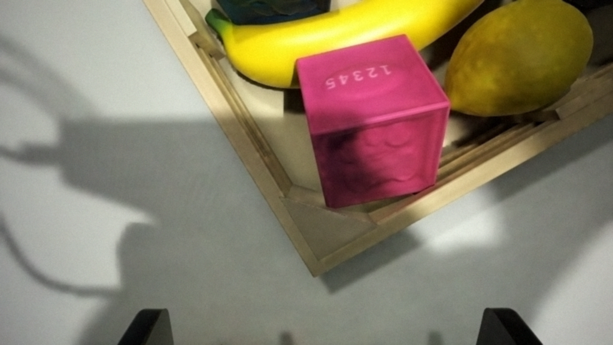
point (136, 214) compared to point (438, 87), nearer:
point (438, 87)
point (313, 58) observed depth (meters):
0.16
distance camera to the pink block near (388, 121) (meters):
0.13
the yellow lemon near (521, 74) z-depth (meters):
0.14
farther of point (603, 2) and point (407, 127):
point (603, 2)
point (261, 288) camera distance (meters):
0.22
